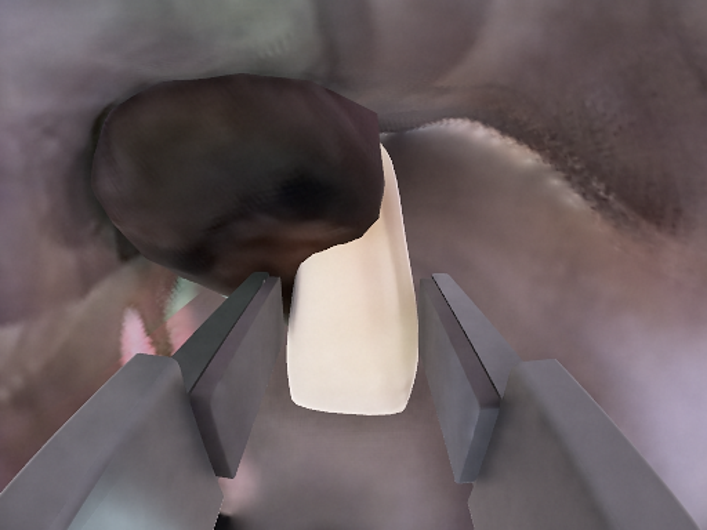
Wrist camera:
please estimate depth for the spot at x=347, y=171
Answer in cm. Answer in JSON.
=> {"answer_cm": 7.0}
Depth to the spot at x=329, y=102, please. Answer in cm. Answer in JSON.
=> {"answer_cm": 7.1}
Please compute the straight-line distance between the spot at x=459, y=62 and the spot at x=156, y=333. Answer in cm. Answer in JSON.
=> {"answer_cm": 10.8}
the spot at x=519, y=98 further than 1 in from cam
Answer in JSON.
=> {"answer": true}
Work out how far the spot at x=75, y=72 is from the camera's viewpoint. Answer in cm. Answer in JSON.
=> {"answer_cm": 4.1}
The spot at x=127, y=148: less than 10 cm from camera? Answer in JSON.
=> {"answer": true}
